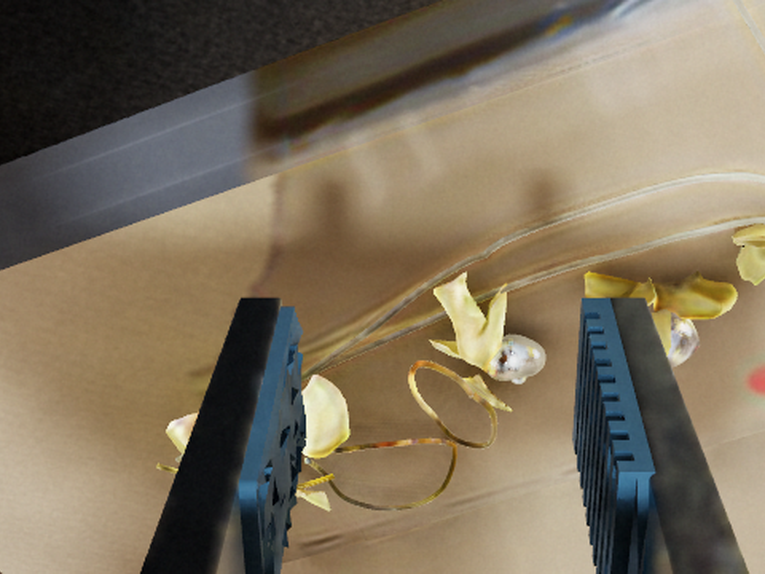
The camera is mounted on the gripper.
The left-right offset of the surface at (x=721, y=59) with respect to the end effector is 6.6 cm to the right.
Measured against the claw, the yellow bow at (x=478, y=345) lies right.
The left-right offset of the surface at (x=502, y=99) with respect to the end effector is 1.5 cm to the right.
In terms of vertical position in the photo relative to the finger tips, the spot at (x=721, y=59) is further up.
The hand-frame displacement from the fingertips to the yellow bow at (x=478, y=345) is 1.1 cm to the right, 8.2 cm down and 14.5 cm forward.
